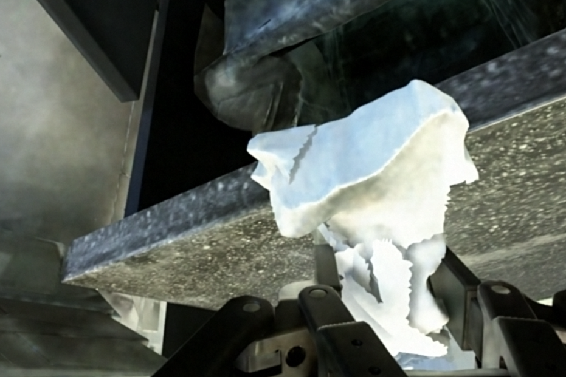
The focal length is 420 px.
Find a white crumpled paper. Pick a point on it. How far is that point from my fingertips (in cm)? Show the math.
Where the fingertips would meet: pixel (378, 265), depth ~ 16.6 cm
White crumpled paper: pixel (400, 141), depth ~ 12.6 cm
Forward = object depth - fingertip depth = 12.6 - 16.6 = -4.0 cm
Right of the fingertips ~ 0.0 cm
Down from the fingertips ~ -4.9 cm
Straight-line distance = sqrt(forward**2 + right**2 + down**2) = sqrt((-4.0)**2 + 0.0**2 + (-4.9)**2) = 6.3 cm
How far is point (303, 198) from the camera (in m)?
0.130
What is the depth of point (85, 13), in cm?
35.2
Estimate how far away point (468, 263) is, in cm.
38.2
